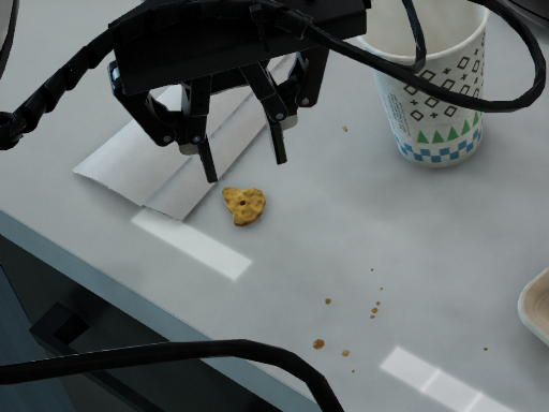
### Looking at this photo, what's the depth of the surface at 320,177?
96.6 centimeters

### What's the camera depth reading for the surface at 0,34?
27.4 centimeters

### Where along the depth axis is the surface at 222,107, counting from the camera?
101.1 centimeters

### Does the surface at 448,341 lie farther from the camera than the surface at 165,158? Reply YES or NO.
NO

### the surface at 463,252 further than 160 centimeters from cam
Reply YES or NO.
NO

